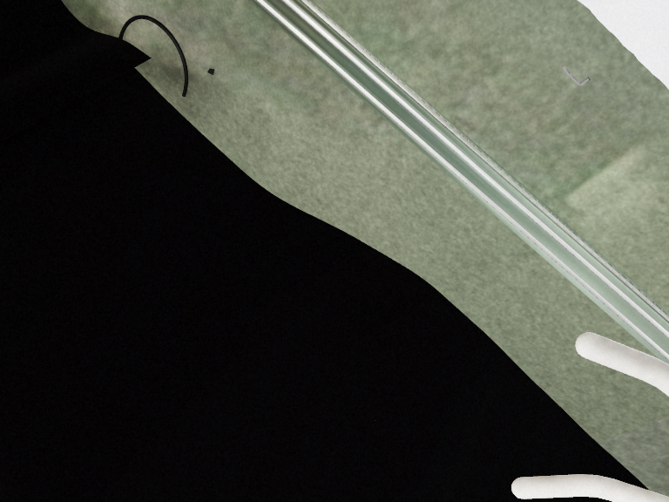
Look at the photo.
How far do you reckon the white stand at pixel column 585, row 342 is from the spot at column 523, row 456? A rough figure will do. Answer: 5 feet
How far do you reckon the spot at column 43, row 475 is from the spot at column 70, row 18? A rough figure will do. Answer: 3 feet
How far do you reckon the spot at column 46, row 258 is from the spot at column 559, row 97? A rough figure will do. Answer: 3 feet
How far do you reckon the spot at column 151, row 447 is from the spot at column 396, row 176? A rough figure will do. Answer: 2 feet
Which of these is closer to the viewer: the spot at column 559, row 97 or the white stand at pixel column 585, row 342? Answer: The white stand at pixel column 585, row 342
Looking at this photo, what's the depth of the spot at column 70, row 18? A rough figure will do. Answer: 6 feet
